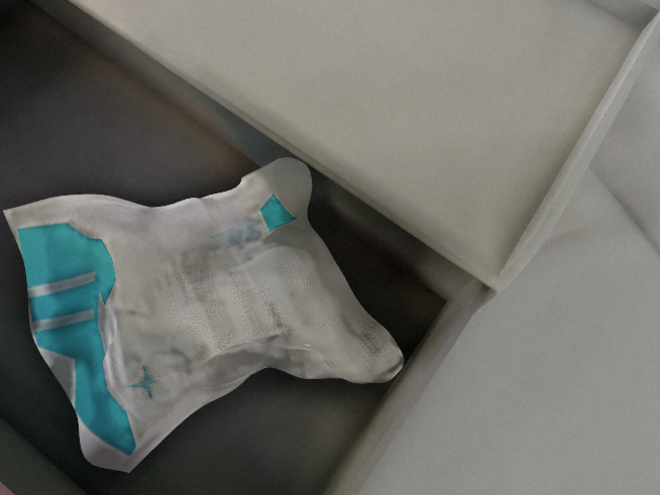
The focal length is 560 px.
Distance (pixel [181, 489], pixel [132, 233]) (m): 0.088
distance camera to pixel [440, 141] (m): 0.185
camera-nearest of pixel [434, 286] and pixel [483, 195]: pixel [483, 195]
